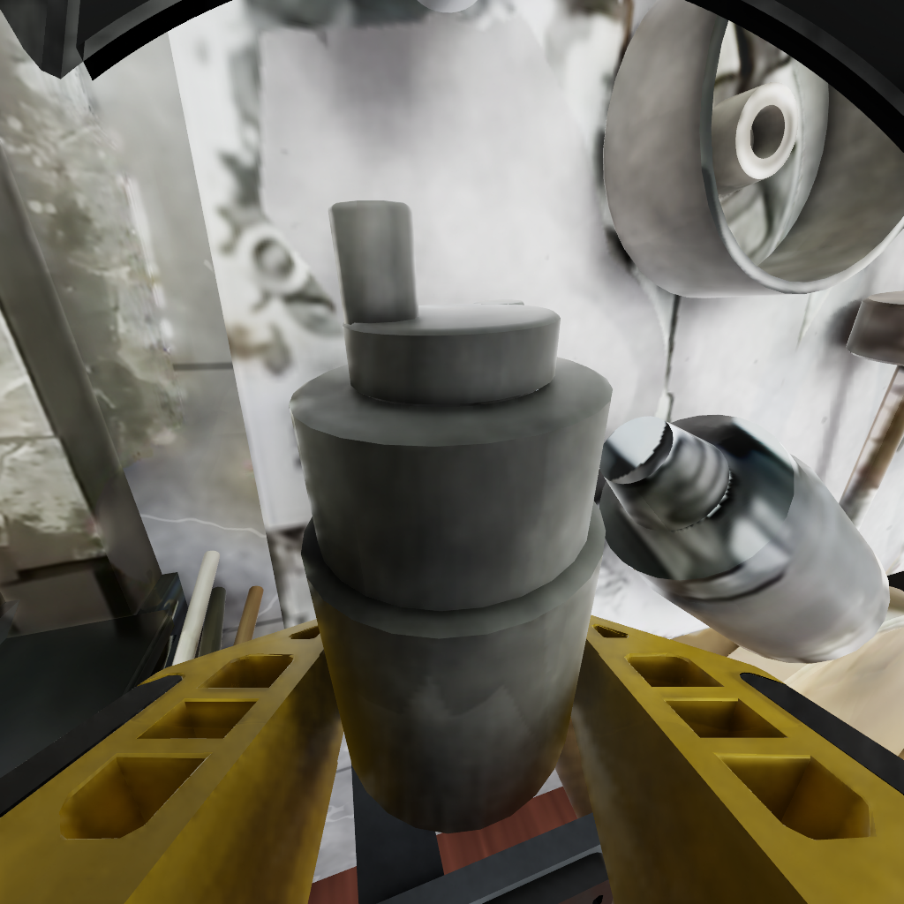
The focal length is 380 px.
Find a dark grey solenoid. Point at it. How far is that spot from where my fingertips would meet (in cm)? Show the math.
Where the fingertips would meet: at (457, 631), depth ≈ 9.2 cm
Dark grey solenoid: at (453, 647), depth ≈ 4.4 cm
Forward = object depth - fingertip depth = 4.4 - 9.2 = -4.8 cm
Right of the fingertips ≈ -0.1 cm
Down from the fingertips ≈ -2.1 cm
Distance = √(forward² + right² + down²) = √((-4.8)² + (-0.1)² + (-2.1)²) = 5.2 cm
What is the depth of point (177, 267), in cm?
44.4
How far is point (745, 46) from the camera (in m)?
0.086
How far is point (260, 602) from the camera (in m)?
0.596
